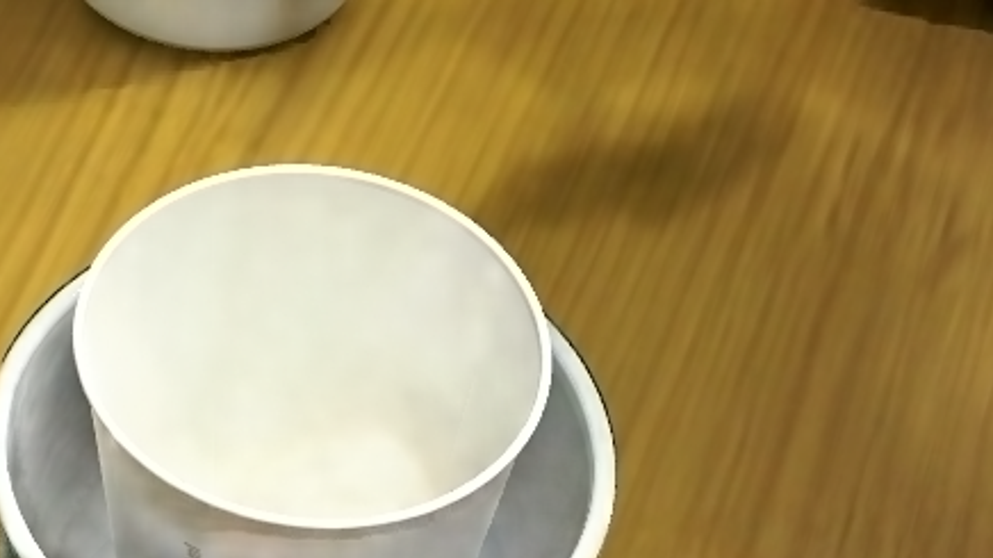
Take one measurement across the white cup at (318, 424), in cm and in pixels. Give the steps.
True span ≈ 8.0 cm
Opposite edges: (93, 424), (537, 424)
Apparent span = 537 - 93 = 444 px
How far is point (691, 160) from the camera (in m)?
0.881
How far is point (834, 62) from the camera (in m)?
0.909
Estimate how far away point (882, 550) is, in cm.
79.7
